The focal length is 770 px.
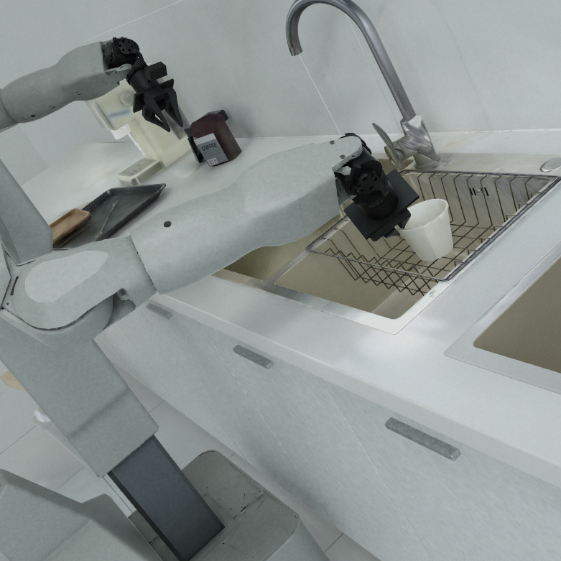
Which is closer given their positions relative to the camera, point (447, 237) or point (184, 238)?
point (184, 238)

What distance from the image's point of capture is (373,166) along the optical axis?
3.450 feet

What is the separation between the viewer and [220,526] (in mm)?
1755

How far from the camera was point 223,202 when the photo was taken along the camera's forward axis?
3.327ft

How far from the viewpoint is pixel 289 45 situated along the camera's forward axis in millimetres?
1414

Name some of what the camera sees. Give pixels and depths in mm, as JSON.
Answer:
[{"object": "brown rectangular tray", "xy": [76, 215], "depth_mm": 2332}, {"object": "wire sink rack", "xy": [464, 264], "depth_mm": 1041}, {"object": "white cup", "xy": [433, 231], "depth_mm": 1216}, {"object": "grey gooseneck faucet", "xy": [413, 139], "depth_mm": 1369}, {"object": "coffee machine drip tray", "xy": [151, 166], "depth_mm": 2380}]

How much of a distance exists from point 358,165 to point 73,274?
0.397 metres

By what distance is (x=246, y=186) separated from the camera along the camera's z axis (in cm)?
102.8

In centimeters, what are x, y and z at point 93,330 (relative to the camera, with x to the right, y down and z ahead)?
(-24.4, 6.5, 101.2)

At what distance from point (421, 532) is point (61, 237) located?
1385 mm

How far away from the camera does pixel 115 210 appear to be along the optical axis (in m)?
2.250

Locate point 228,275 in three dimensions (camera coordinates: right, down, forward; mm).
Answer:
(-95, -9, 1433)

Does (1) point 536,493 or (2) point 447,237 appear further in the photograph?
(2) point 447,237

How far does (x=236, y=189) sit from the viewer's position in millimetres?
1030

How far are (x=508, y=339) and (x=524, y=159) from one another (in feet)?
1.364

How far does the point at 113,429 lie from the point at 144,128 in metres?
1.089

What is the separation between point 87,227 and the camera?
7.387 ft
